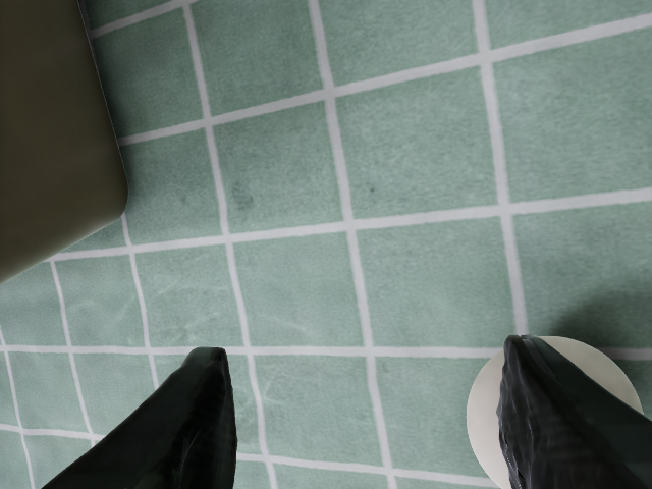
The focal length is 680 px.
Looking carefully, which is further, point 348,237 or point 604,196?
point 348,237

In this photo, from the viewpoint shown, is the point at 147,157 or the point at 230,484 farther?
the point at 147,157

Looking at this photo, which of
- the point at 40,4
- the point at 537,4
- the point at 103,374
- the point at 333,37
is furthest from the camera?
the point at 103,374

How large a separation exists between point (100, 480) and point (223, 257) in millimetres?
157

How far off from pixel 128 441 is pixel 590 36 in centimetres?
13.7

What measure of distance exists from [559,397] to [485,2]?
115 millimetres

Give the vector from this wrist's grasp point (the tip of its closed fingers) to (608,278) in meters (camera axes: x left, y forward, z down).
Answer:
(-0.062, 0.049, -0.016)

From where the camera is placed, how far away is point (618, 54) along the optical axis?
159mm

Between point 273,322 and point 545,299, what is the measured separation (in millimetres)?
90

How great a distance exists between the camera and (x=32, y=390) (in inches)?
12.13

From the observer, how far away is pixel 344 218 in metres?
0.206

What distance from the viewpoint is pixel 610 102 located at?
0.162 m

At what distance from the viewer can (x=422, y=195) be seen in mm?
191

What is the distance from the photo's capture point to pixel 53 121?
0.722 feet

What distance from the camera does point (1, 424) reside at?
1.077ft

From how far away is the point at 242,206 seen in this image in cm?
22.5

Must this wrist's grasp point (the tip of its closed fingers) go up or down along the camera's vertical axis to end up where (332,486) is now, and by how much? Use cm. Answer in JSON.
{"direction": "down", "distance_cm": 5.6}

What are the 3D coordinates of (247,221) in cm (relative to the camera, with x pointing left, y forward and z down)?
(2.6, 22.5, -0.8)

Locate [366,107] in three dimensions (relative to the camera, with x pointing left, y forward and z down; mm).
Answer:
(-11, 195, -39)

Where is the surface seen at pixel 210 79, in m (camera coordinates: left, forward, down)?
(0.038, 0.224, -0.054)

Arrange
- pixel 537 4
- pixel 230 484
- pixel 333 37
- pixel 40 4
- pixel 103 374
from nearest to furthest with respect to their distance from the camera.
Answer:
pixel 230 484
pixel 537 4
pixel 333 37
pixel 40 4
pixel 103 374

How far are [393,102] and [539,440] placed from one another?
0.380 ft

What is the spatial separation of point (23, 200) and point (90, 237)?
0.220 ft

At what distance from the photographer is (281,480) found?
240 mm

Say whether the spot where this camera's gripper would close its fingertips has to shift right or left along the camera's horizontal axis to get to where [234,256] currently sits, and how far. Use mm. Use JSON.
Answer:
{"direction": "left", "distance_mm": 39}

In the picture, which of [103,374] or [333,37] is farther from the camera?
[103,374]

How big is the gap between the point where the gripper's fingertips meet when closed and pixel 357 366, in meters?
0.094
